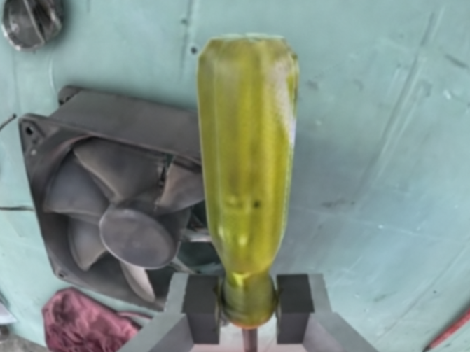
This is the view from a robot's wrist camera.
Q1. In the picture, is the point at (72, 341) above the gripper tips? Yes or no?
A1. No.

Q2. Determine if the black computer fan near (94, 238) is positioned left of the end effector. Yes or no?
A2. Yes.

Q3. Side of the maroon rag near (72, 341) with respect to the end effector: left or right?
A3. Left.

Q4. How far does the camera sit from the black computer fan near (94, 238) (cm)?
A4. 16.7 cm.

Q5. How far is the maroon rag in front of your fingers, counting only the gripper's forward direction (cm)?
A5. 7.0 cm.

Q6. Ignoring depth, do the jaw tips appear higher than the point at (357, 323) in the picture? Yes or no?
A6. Yes.

